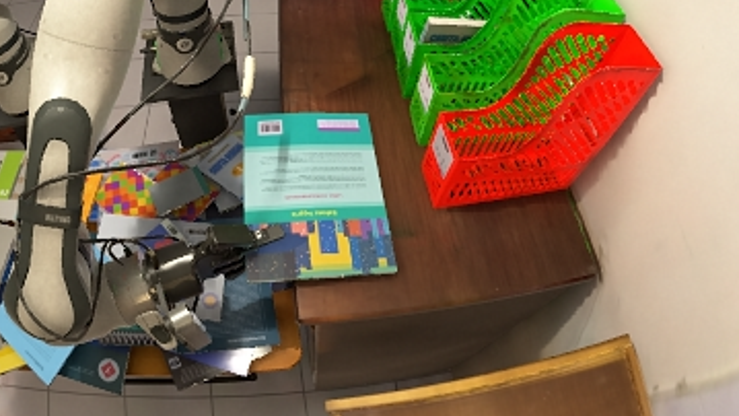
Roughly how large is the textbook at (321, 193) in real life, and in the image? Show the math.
Real span: about 19.3 cm
Endpoints: (245, 199), (380, 190)
Span in the image = sqrt((380 - 245)^2 + (199 - 190)^2) = 135 px
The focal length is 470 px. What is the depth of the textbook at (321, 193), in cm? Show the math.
Distance = focal length * real span / span in the image = 470 * 19.3 / 135 = 67.2 cm
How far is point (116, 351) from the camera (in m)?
0.63
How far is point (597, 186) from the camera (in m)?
0.69
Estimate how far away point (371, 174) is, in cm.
68.9
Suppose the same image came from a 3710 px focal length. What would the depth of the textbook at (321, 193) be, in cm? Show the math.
Distance = focal length * real span / span in the image = 3710 * 19.3 / 135 = 530.4 cm
